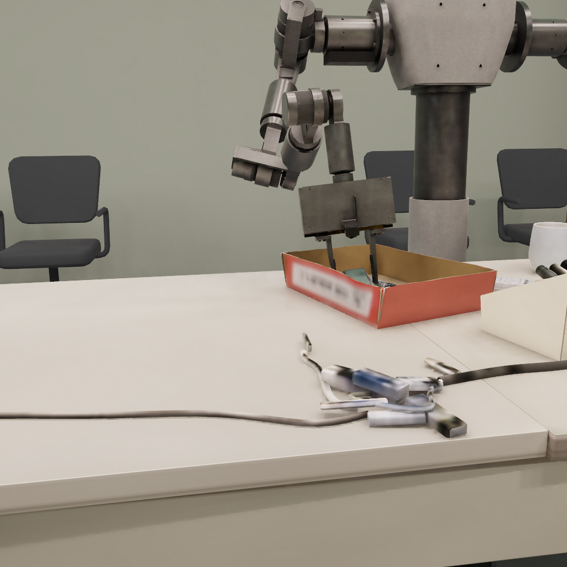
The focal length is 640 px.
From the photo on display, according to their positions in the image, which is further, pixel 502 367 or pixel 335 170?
pixel 335 170

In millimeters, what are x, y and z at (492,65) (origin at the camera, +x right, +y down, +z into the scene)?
(519, -543, 1589)

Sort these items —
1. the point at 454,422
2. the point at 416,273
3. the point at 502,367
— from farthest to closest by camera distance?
the point at 416,273 → the point at 502,367 → the point at 454,422

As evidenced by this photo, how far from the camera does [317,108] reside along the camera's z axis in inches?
43.91

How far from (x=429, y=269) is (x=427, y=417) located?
59.0 cm

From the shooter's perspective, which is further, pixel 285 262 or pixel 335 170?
pixel 285 262

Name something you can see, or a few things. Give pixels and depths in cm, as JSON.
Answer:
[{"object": "cream open box", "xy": [542, 321], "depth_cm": 85.5}]

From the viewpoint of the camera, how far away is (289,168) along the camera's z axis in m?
1.330

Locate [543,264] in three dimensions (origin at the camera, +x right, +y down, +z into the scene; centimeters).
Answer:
(54.4, -4.0, 133.9)

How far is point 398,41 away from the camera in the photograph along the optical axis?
1.576 meters

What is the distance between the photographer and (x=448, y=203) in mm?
1665

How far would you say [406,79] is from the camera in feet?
5.293

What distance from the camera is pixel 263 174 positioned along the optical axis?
1.404 meters

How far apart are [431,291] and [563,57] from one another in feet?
3.619

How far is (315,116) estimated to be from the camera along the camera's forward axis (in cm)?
112.3

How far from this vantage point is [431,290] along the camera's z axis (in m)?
1.011

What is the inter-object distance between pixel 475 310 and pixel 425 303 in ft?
0.382

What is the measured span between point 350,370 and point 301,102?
55.1cm
